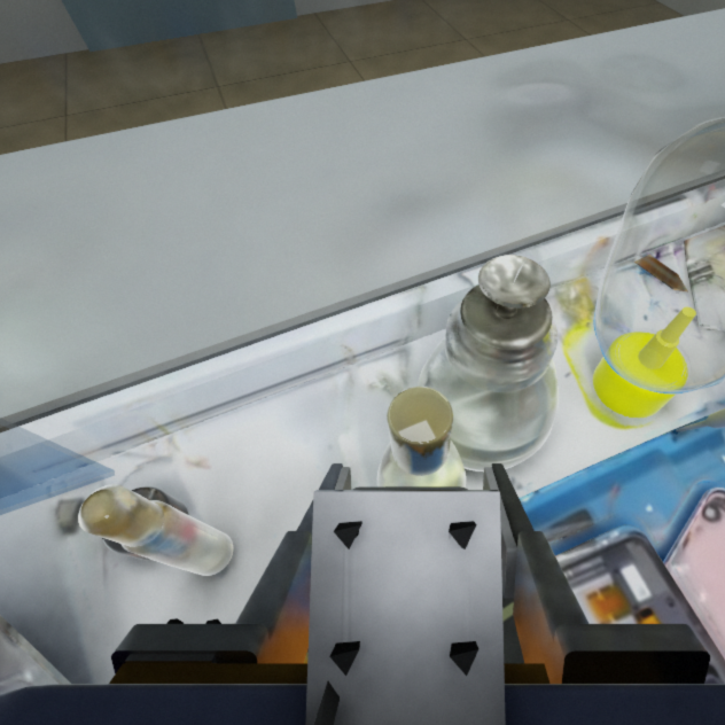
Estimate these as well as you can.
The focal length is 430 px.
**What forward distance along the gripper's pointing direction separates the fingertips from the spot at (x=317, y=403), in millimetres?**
79 mm

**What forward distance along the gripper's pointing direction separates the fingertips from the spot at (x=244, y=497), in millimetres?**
39 mm

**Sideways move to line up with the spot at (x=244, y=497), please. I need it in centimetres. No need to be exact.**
9 cm left

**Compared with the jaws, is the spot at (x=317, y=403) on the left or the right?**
left

